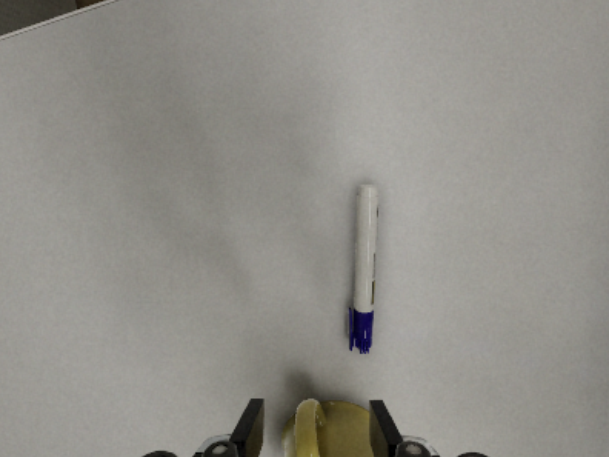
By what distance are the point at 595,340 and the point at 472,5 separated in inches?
11.07

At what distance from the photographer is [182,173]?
0.624 ft

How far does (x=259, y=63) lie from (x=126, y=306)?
205 mm

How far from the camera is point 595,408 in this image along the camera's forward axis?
0.232 metres

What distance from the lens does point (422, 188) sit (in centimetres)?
18.6

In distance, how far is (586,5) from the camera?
15.6 centimetres

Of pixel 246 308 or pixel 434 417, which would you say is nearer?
pixel 246 308

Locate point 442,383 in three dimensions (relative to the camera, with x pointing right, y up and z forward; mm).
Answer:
(127, -142, 230)

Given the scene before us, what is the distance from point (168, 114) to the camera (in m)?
0.181

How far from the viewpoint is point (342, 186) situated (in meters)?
0.188

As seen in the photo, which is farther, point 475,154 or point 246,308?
point 246,308

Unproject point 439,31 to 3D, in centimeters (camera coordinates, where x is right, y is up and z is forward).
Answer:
(8.3, 11.8, 16.3)

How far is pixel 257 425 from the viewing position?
0.120 m

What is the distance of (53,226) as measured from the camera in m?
0.204

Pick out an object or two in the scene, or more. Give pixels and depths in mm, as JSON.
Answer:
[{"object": "white marker", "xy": [368, 256], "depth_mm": 185}]

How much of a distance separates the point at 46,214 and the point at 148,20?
14.8cm

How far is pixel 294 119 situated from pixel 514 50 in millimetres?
142
